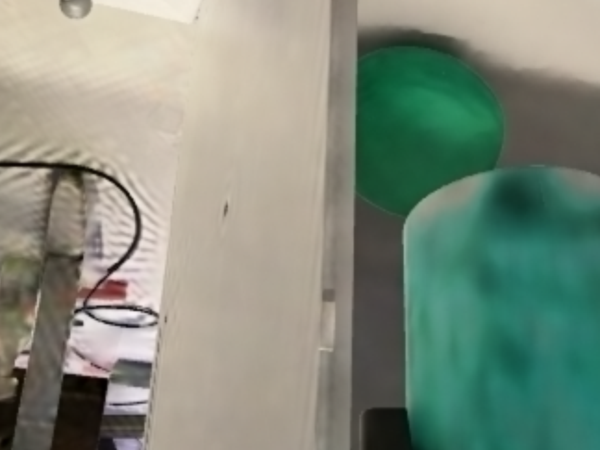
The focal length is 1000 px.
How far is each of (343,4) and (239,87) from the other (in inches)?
5.37

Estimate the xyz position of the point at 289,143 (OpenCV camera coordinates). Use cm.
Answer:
(-0.3, -2.6, 31.7)

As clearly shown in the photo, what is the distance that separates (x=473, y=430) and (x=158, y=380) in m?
0.378

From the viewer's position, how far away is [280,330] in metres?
0.288

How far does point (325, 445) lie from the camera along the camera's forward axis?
0.779 ft

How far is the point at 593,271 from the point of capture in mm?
148

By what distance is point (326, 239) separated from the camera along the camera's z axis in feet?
0.855

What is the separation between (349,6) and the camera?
11.70 inches

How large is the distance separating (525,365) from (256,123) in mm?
248

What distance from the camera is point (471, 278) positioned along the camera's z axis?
0.496 ft

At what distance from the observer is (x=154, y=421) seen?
491 millimetres

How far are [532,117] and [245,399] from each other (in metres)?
0.190

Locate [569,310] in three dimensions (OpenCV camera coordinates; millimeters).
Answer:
(39, 12, 144)

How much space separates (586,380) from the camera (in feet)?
0.454

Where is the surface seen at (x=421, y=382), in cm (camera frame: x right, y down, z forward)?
(1.8, 2.4, 15.3)

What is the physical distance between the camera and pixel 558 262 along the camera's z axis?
148 mm
